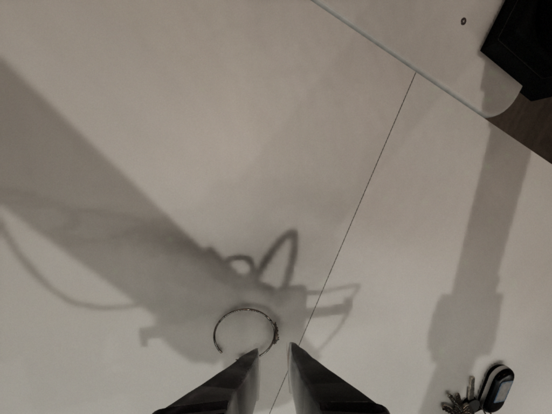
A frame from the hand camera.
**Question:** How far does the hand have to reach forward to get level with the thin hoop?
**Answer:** approx. 1.0 in

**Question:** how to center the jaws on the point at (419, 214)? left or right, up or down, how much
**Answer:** 5.5 in right, then 3.8 in up

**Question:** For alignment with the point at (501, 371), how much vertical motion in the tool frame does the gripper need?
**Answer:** 4.4 in down

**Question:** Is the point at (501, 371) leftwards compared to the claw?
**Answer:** nope

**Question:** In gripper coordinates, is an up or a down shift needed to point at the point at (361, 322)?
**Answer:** down

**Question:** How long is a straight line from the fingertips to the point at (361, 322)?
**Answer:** approx. 4.2 in

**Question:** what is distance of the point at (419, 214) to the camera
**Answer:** approx. 6.8 in

